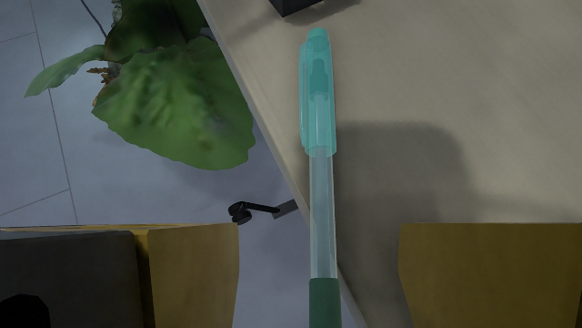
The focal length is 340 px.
Input: What's the distance from my viewpoint to the green pen @ x=318, y=102? Use millimetres.
Output: The camera is separated from the green pen @ x=318, y=102 by 119mm.
Input: What is the true 3D distance from the green pen @ x=318, y=102 to the spot at x=391, y=95? Use millimetres.
Output: The vector from the green pen @ x=318, y=102 to the spot at x=391, y=95 has a length of 34mm.
Input: Estimate the camera's range to the spot at x=532, y=114. Use millimetres.
Output: The spot at x=532, y=114 lies at roughly 131mm from the camera.
Input: Find the distance between the spot at x=436, y=152 and the camera. Use millimetres.
Output: Seen from the camera, the spot at x=436, y=152 lies at a depth of 123mm.
Input: Find the depth of the spot at x=391, y=95. Use millimetres.
Output: The depth of the spot at x=391, y=95 is 134mm.
Input: Which sits further from the lens, the spot at x=282, y=212 or the spot at x=122, y=231?
Output: Measured from the camera, the farther of the spot at x=122, y=231 and the spot at x=282, y=212 is the spot at x=282, y=212.
Input: Which of the spot at x=348, y=4 and the spot at x=433, y=159 is at the greater distance from the camera?
Output: From the camera's viewpoint, the farther of the spot at x=348, y=4 and the spot at x=433, y=159 is the spot at x=348, y=4.
Input: Calculate the distance from the spot at x=348, y=4 to the spot at x=122, y=231. Use millimetres.
Output: The Euclidean distance from the spot at x=348, y=4 to the spot at x=122, y=231 measures 152mm.
